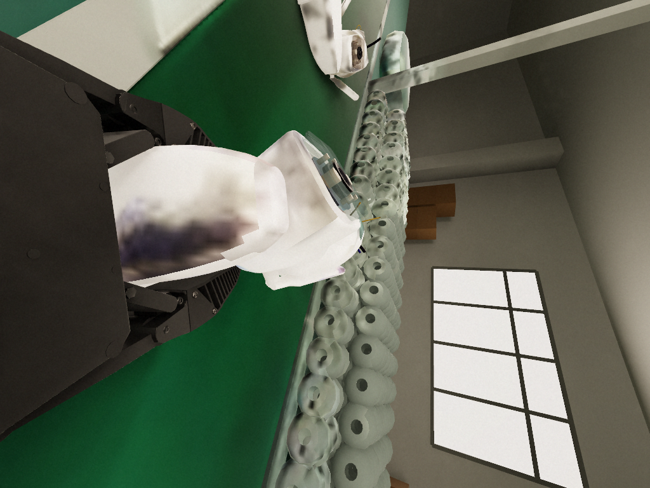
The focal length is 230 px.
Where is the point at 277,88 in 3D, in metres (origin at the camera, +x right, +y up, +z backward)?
(-0.078, 0.256, -0.379)

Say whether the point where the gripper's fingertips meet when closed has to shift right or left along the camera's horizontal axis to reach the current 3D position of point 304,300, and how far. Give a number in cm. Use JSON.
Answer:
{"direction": "right", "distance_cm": 3.6}

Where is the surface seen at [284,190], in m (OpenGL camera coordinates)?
(-0.020, 0.027, -0.115)

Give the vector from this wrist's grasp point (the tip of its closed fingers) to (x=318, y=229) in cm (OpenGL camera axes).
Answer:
(7.4, -1.0, 6.3)

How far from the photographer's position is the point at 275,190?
10.7 cm

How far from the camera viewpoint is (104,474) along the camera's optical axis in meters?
0.18

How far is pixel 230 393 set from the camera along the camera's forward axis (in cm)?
28.9

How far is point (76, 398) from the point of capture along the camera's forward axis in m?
0.17

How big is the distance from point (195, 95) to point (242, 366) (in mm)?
332

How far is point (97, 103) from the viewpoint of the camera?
84mm

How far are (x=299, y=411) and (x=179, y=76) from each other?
1.755ft

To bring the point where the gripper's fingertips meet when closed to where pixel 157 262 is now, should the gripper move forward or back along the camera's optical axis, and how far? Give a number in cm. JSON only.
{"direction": "back", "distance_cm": 7.9}

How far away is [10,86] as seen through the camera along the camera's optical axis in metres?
0.05

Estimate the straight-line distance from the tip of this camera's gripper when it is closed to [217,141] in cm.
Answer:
14.9

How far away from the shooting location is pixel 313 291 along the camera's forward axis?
1.573 feet

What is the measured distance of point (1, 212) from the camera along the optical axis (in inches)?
1.85

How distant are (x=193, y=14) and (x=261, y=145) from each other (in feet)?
0.48

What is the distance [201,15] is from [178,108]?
114 millimetres

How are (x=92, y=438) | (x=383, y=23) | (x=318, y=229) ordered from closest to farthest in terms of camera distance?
(x=318, y=229) → (x=92, y=438) → (x=383, y=23)

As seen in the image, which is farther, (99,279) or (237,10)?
(237,10)

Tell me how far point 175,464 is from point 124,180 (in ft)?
0.92

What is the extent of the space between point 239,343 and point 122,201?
0.819 feet

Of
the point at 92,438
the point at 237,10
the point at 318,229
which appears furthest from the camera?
the point at 237,10

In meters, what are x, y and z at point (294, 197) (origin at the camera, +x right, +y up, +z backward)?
(-0.015, 0.023, -0.115)

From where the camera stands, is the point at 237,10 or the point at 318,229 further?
the point at 237,10

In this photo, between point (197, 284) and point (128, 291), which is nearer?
point (128, 291)

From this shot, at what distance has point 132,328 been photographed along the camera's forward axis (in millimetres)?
98
